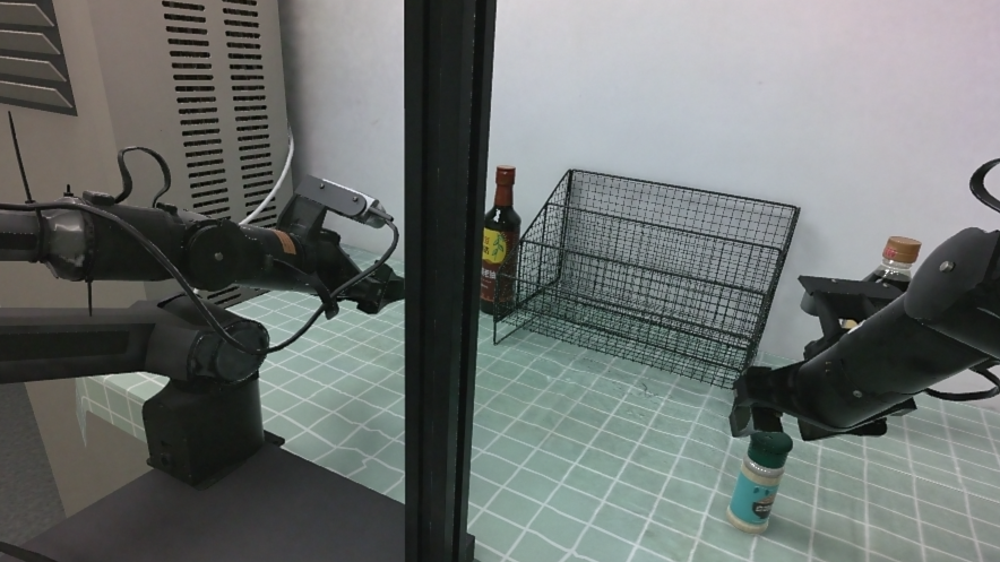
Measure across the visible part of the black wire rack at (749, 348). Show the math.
Real size ~ 36.8 cm
Opposite edges: (511, 250), (772, 299)
Size in pixels = sqrt((772 - 511)**2 + (299 - 250)**2) = 266 px
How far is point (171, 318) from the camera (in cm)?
47.4
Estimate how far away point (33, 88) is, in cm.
86.1
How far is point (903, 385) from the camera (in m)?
0.38
